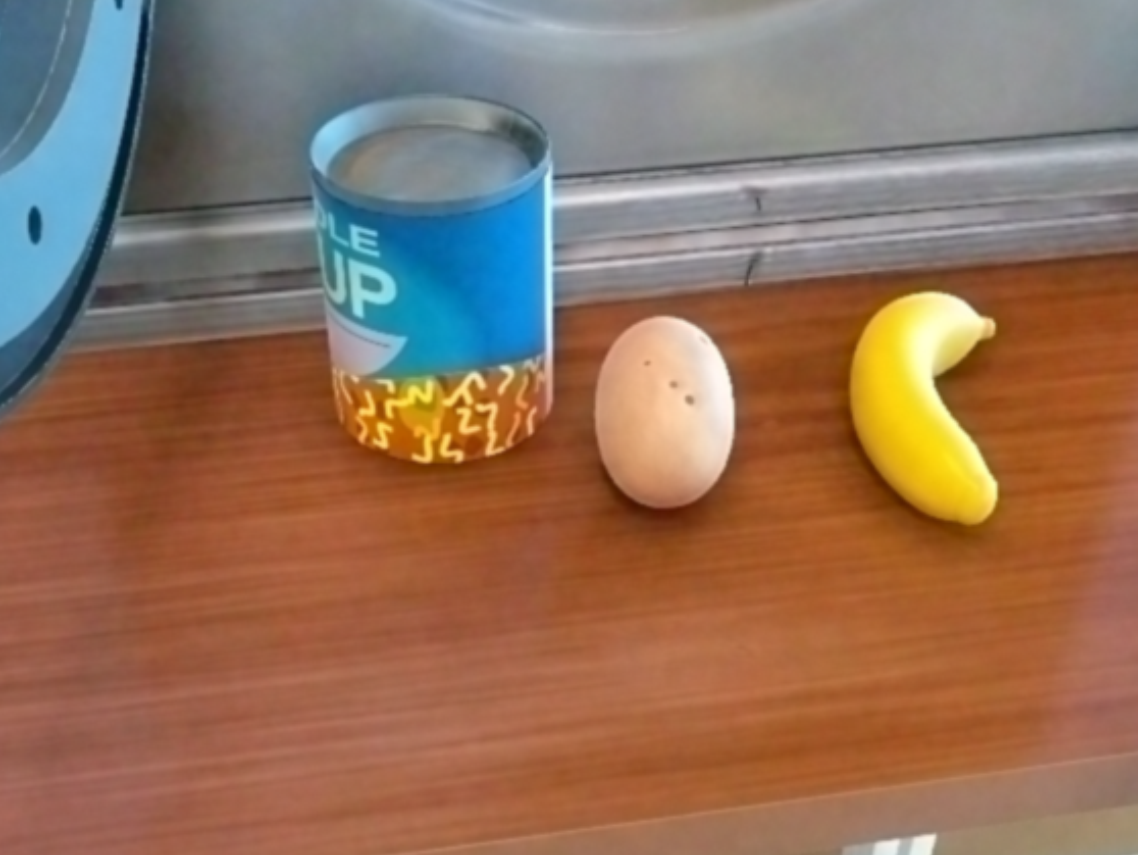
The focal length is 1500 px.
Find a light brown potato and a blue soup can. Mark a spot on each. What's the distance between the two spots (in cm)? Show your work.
Light brown potato: at (661, 384), depth ≈ 38.0 cm
Blue soup can: at (472, 209), depth ≈ 36.9 cm
Gap in the image plane ≈ 6.4 cm
Depth gap = 38.0 - 36.9 = 1.1 cm
Straight-line distance = √(gap in the image plane² + depth gap²) = √(6.4² + 1.1²) = 6.5 cm
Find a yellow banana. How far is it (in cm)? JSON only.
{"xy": [947, 327], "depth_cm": 42.7}
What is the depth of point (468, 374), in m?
0.398
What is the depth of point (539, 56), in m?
0.435
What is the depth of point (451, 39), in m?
0.427
